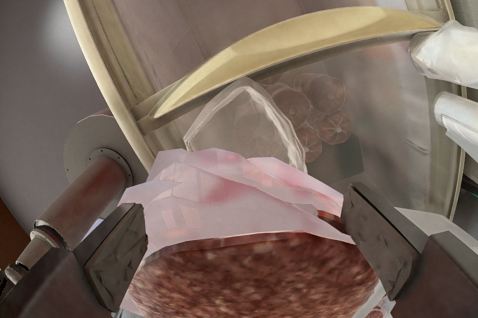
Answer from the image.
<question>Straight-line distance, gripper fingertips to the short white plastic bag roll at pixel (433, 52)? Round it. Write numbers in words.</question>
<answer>Twenty-eight centimetres</answer>
